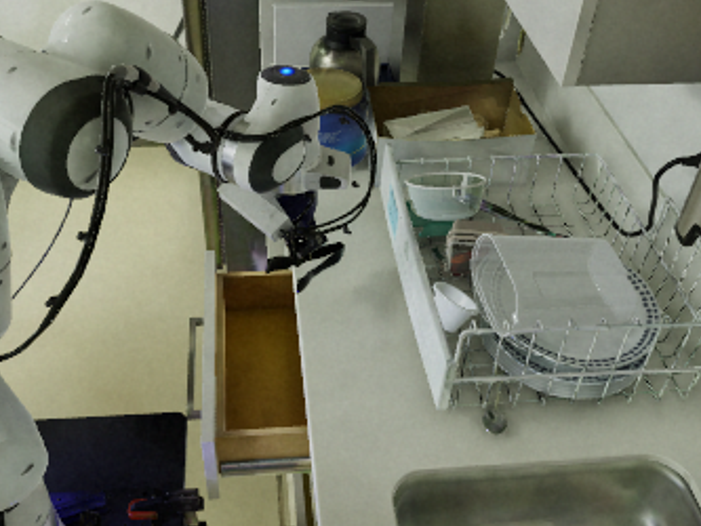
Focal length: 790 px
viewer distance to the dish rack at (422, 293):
120 cm
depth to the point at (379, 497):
106 cm
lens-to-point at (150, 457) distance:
122 cm
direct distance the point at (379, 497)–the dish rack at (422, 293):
31 cm
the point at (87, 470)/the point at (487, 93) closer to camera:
the point at (87, 470)
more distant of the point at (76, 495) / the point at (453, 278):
the point at (453, 278)
